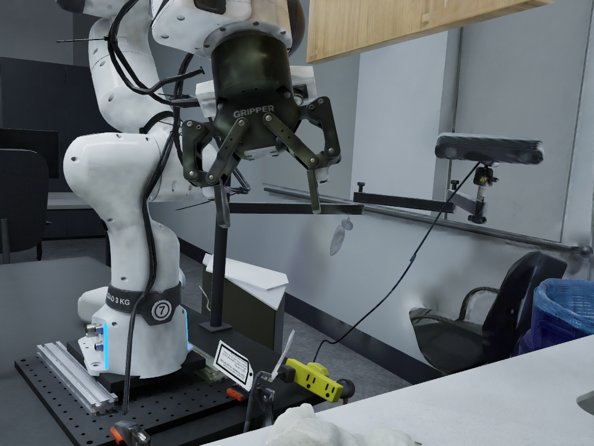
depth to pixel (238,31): 48 centimetres
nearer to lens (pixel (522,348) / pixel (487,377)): pixel (487,377)
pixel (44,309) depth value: 127 centimetres
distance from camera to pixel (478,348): 207 centimetres
